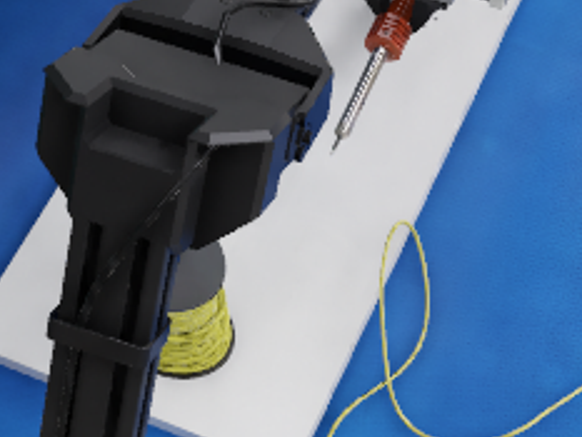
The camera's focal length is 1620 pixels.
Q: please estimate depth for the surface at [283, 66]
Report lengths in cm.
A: 70.6
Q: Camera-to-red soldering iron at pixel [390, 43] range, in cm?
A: 106.9
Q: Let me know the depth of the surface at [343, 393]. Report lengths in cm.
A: 103.3
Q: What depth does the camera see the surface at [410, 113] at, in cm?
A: 111.4
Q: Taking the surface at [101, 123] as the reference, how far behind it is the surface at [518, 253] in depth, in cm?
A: 41.9
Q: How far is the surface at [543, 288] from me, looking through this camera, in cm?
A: 106.4
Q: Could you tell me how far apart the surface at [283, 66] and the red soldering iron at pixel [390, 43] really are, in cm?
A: 37.3
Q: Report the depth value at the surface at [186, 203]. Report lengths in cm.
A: 64.5
